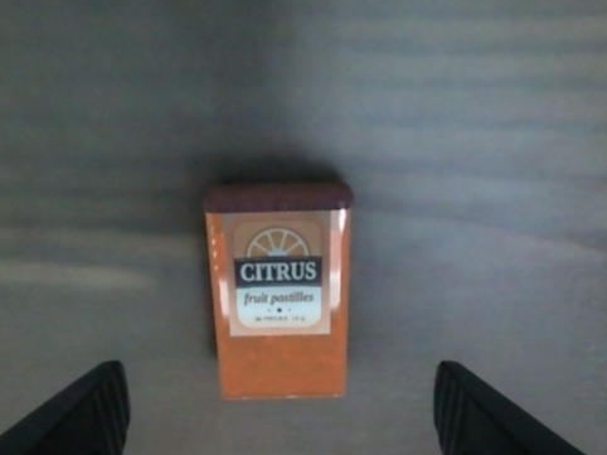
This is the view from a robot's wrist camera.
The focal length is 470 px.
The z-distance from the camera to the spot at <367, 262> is 5.7 in.
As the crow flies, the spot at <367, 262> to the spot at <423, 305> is 0.9 in.
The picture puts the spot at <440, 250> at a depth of 5.7 in.
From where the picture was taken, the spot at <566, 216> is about 5.6 in away.
